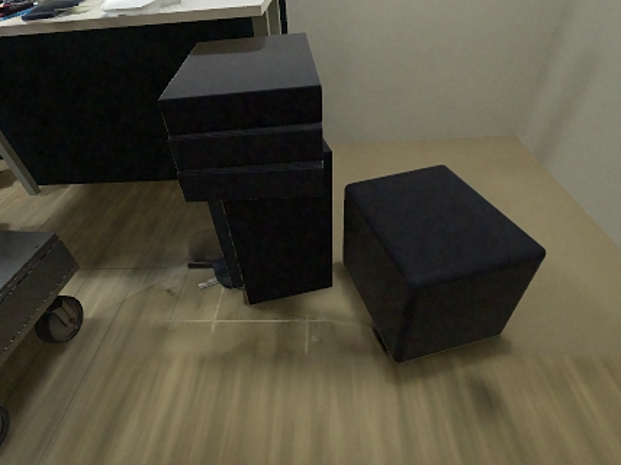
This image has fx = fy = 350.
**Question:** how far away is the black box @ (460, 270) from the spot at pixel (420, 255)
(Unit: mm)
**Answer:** 93

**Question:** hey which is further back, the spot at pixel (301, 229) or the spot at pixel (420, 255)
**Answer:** spot at pixel (301, 229)

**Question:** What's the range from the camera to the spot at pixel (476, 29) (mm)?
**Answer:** 1708

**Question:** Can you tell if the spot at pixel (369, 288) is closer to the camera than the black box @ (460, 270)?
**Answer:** no

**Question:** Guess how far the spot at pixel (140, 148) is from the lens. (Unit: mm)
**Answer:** 1740

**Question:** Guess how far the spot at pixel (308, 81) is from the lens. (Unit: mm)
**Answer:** 659

